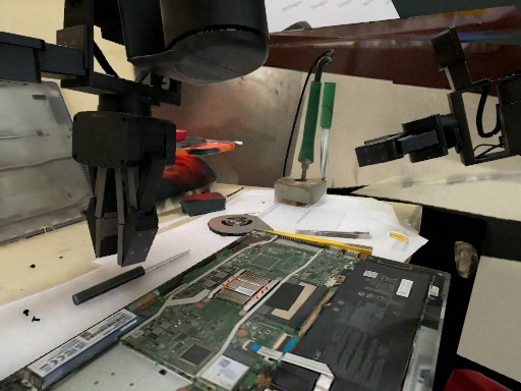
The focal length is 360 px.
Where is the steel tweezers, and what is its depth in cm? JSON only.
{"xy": [361, 233], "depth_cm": 48.1}
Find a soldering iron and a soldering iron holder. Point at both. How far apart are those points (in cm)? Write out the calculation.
Soldering iron: at (305, 148), depth: about 59.6 cm
Soldering iron holder: at (297, 187), depth: about 60.6 cm
Gap across the image: about 6.7 cm
Depth gap = 60.6 - 59.6 = 1.0 cm
Straight-line distance = sqrt(gap across the image^2 + depth gap^2) = sqrt(6.7^2 + 1.0^2) = 6.8 cm
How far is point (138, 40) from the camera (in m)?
0.281
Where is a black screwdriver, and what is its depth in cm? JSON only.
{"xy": [89, 292], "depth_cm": 31.5}
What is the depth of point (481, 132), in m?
0.478
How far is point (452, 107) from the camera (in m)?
0.461
